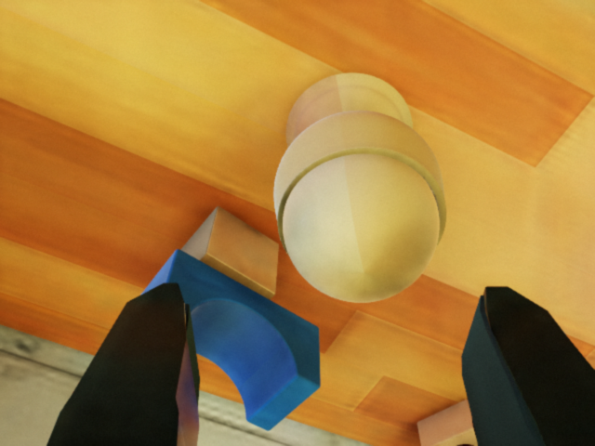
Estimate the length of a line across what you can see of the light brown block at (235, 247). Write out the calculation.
Physical size ~ 3.4 cm
Edge pixels: (199, 227), (276, 271)
Size in pixels = sqrt((276 - 199)**2 + (271 - 227)**2) = 89 px
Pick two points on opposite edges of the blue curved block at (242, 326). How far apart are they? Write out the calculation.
Physical size ~ 6.5 cm
Edge pixels: (178, 249), (304, 400)
Size in pixels = sqrt((304 - 178)**2 + (400 - 249)**2) = 197 px
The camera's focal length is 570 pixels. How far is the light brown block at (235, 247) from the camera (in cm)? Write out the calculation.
Depth = focal length * physical size / size in pixels = 570 * 3.4 / 89 = 21.8 cm
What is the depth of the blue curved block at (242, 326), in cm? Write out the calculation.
Depth = focal length * physical size / size in pixels = 570 * 6.5 / 197 = 18.8 cm
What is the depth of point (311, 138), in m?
0.149
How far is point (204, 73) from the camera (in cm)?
18.7
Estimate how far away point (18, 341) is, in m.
0.250
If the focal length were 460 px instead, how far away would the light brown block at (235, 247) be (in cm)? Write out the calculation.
Depth = focal length * physical size / size in pixels = 460 * 3.4 / 89 = 17.6 cm
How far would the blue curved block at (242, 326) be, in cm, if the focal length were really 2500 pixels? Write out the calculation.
Depth = focal length * physical size / size in pixels = 2500 * 6.5 / 197 = 82.5 cm
